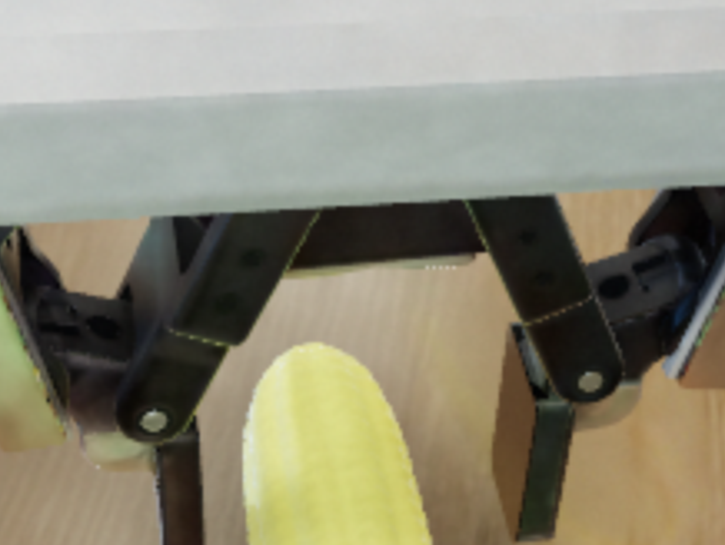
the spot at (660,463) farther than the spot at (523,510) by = 5.3 cm
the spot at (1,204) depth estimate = 12.9 cm
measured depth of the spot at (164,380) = 26.0 cm
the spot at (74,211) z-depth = 13.2 cm
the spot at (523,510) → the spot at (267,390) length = 5.8 cm
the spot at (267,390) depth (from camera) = 32.6 cm
